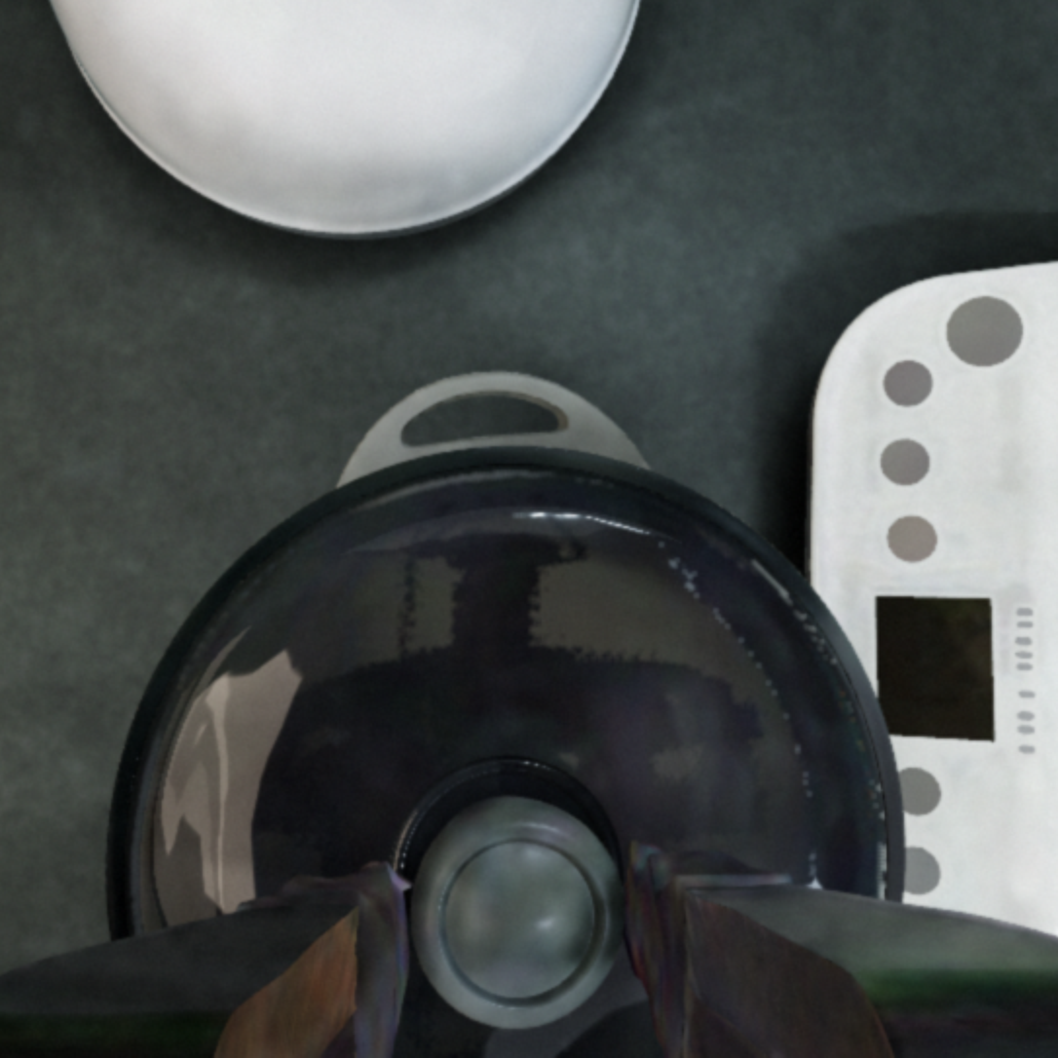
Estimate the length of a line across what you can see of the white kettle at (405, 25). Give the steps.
Physical size ≈ 10.7 cm
Edge pixels: (60, 25), (632, 25)
Size in pixels = 632 - 60 = 572 px
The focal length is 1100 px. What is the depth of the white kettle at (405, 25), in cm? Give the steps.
Distance from the camera = focal length × physical size / size in pixels = 1100 × 10.7 / 572 = 20.6 cm
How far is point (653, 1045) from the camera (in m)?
0.153
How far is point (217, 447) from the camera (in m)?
0.239
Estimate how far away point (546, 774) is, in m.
0.152
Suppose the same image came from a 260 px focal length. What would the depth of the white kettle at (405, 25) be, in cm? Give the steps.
Distance from the camera = focal length × physical size / size in pixels = 260 × 10.7 / 572 = 4.9 cm
